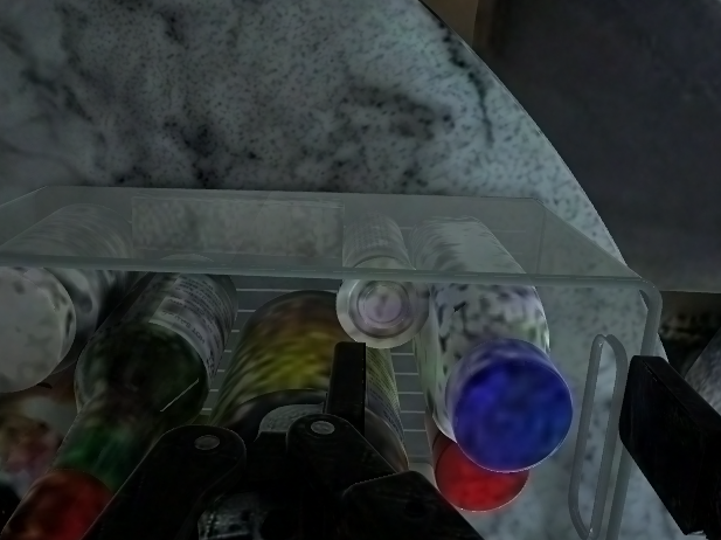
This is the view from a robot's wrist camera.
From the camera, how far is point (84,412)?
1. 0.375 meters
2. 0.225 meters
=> 2. 0.225 meters
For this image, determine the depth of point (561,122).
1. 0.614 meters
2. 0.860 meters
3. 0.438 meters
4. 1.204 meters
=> 1. 0.614 meters
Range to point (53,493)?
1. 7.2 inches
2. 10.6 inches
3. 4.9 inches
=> 1. 7.2 inches
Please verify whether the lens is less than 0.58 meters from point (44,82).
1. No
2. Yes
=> 2. Yes
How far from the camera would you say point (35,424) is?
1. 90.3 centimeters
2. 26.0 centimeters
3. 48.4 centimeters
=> 2. 26.0 centimeters
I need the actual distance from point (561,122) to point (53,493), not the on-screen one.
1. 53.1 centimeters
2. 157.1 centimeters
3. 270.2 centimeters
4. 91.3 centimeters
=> 1. 53.1 centimeters
